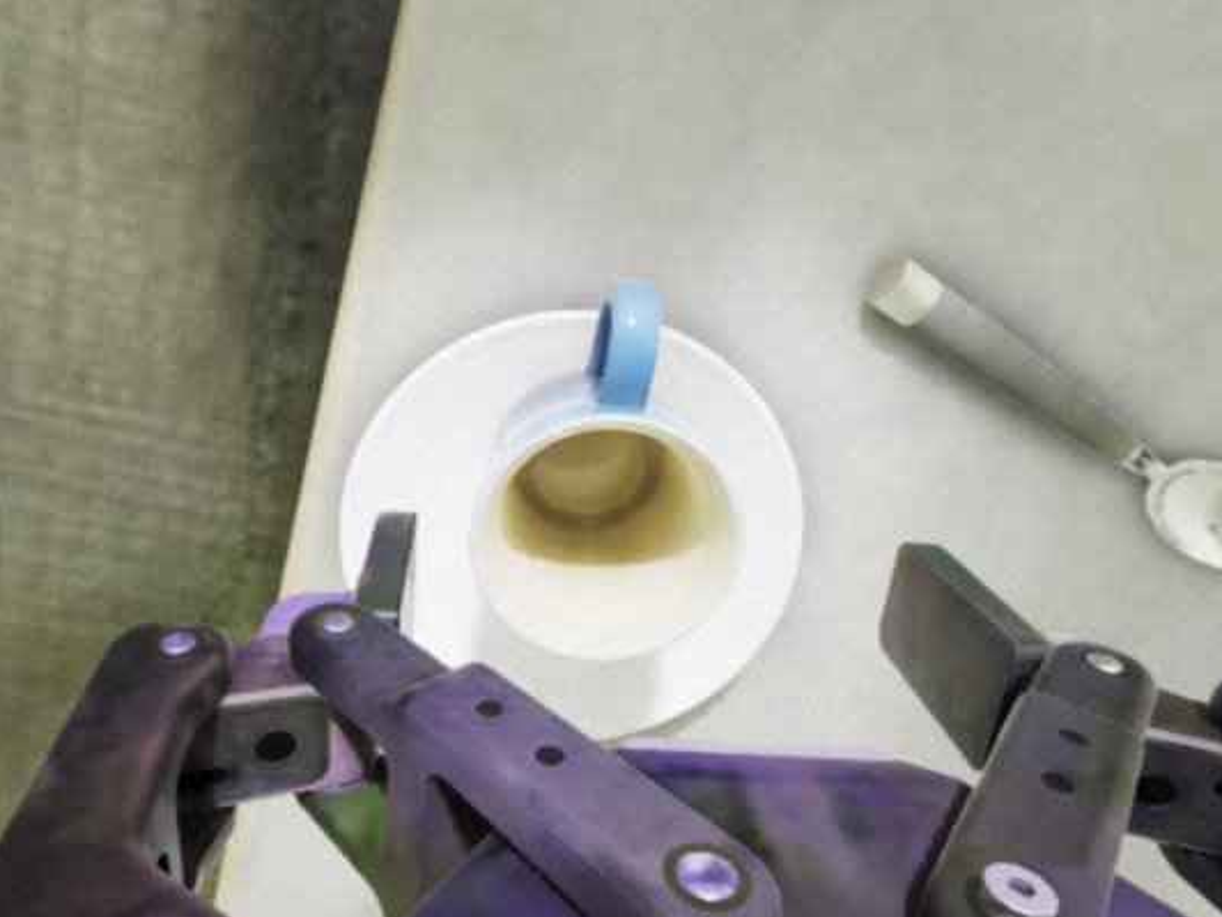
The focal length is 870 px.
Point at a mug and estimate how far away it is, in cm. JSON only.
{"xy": [630, 522], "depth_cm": 25.6}
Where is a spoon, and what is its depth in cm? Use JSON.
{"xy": [1209, 513], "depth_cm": 28.3}
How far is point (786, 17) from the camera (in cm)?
23.3
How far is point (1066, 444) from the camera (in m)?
0.276
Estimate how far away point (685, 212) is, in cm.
24.9
